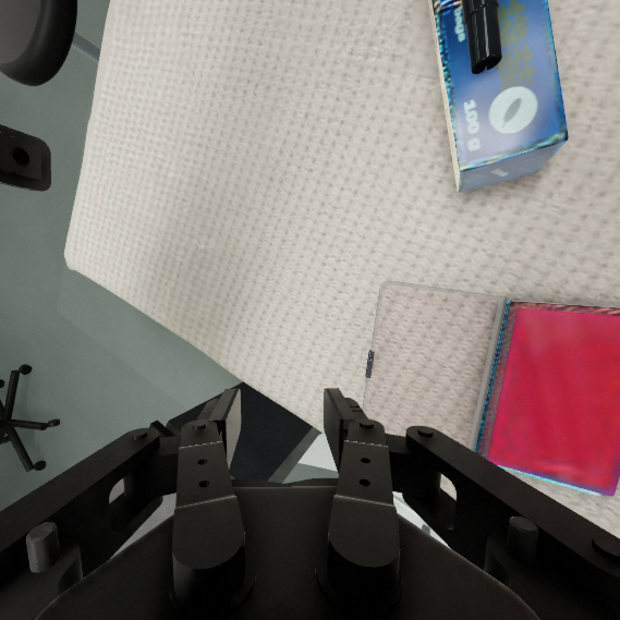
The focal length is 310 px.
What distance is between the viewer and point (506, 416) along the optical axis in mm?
230

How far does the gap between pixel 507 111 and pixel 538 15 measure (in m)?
0.045

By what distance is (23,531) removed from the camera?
2.23 inches

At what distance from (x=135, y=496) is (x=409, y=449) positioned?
0.295ft

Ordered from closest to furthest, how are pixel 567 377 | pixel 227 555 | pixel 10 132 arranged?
1. pixel 227 555
2. pixel 10 132
3. pixel 567 377

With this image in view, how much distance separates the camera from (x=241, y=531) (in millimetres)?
52

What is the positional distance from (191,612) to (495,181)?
0.266m

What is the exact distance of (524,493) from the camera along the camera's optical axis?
7.8 centimetres

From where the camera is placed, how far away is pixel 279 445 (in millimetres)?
425

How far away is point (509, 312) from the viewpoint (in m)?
0.226

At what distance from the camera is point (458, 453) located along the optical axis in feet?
0.309

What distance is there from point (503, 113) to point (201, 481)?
23.0 cm

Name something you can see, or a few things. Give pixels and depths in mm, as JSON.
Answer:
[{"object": "flat case", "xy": [473, 376], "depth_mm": 231}, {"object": "black marker cap", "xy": [486, 35], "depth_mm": 177}]

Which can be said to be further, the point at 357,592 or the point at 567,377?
the point at 567,377

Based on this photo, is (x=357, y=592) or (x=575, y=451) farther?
(x=575, y=451)

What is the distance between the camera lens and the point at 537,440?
225mm

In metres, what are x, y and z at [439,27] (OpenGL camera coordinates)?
(0.072, 0.161, -0.196)

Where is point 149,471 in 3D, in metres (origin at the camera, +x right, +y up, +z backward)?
(-0.052, -0.052, -0.092)
